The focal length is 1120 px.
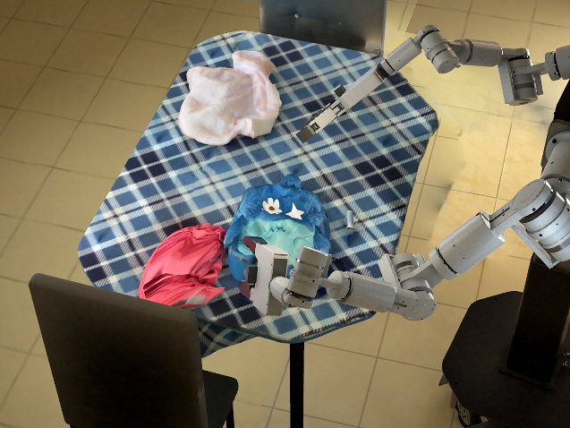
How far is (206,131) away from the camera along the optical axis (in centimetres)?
337.0

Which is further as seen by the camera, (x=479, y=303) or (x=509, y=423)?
(x=479, y=303)

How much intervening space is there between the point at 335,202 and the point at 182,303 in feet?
1.826

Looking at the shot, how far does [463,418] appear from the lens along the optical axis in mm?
3681

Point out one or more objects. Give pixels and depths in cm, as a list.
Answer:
- coral pink crumpled garment [180, 254]: 301.6 cm
- pale pink cloth [236, 98]: 344.4 cm

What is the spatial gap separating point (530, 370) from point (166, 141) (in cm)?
133.2

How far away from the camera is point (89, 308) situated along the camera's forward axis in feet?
8.951

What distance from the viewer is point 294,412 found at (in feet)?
11.110

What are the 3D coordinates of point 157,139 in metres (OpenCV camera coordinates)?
(-0.382, -0.225, 3.386)

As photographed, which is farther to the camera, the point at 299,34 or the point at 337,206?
the point at 299,34

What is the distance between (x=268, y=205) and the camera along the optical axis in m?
3.134

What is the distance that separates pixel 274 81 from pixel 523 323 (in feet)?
3.528

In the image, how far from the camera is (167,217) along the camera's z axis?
10.378 feet

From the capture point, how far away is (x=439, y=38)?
3.053 meters

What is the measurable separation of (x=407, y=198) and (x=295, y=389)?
65.1cm

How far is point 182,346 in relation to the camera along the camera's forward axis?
271.7 cm

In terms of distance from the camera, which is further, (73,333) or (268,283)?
(73,333)

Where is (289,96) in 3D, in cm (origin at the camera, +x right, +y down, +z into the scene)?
(1.4, -36.8, 351.8)
